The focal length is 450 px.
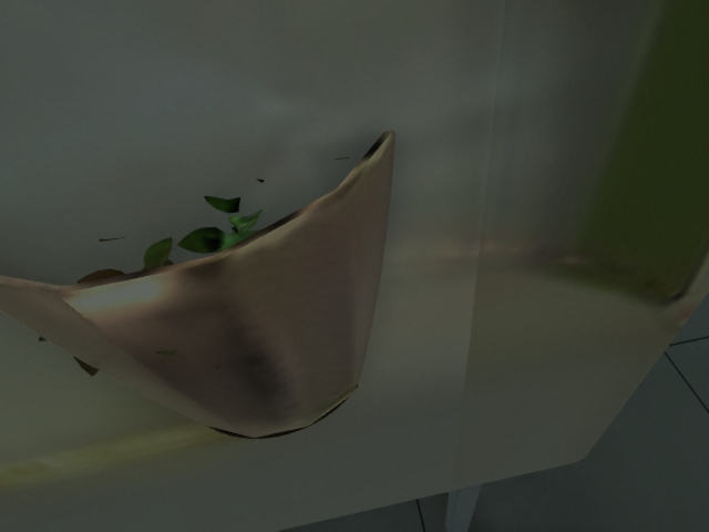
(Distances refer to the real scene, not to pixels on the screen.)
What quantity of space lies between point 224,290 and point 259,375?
4.4cm

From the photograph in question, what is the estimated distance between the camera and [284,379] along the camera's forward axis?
0.14m

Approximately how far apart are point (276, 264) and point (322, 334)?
0.04 meters

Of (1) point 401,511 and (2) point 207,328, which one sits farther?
(1) point 401,511

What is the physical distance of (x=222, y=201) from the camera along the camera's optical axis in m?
0.12

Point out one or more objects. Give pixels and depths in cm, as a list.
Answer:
- pink pot [236, 308]: 10.1 cm

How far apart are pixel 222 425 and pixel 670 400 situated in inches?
40.55

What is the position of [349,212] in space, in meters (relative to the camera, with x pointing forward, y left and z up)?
(0.105, 0.001, 0.013)

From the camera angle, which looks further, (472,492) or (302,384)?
(472,492)

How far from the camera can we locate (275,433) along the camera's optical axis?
189 millimetres

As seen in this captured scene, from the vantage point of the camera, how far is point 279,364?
129 mm

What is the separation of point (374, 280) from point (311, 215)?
55mm

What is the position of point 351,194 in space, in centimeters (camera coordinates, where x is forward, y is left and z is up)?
(10.2, 0.1, 1.6)

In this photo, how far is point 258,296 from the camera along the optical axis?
0.10 meters

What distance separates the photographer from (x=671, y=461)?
2.734ft

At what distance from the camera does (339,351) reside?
0.15m

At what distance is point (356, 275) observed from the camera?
125mm

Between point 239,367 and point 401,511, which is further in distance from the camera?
point 401,511
